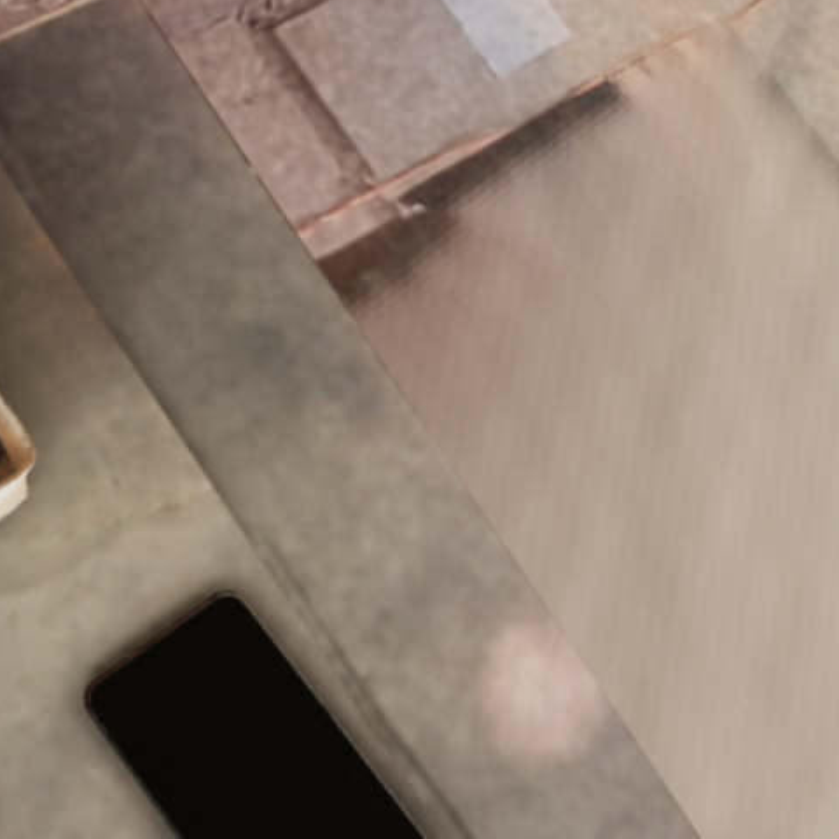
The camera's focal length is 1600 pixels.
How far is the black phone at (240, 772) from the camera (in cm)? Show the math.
Actual size: about 8.0 cm
Opposite edges: (168, 828), (326, 707)
Size in the image = sqrt((326 - 168)^2 + (828 - 707)^2) = 199 px
Depth = focal length * actual size / size in the image = 1600 * 8.0 / 199 = 64.3 cm
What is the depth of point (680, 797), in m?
1.553
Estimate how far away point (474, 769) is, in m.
0.675
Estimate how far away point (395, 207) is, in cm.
175.5
